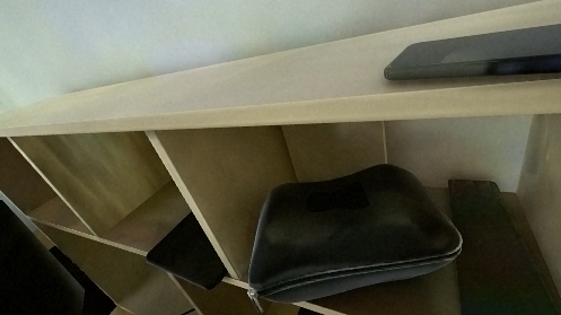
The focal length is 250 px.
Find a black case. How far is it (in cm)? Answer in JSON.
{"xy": [335, 246], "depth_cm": 26.9}
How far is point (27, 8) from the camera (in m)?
0.66
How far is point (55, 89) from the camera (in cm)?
81.9
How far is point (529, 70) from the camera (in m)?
0.12
